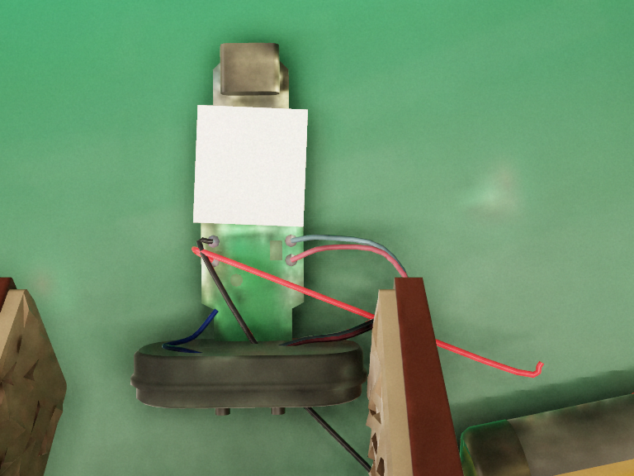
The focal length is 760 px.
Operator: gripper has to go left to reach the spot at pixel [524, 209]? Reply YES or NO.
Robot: NO
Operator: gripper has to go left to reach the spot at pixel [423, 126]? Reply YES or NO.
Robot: NO
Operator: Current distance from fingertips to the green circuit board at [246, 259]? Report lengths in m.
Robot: It's 0.018 metres.
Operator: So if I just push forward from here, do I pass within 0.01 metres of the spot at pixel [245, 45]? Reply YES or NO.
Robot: NO
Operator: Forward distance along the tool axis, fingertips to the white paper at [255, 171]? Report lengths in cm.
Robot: 2.6 centimetres forward.
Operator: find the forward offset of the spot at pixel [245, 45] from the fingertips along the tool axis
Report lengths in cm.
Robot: 3.9 centimetres in the pointing direction.
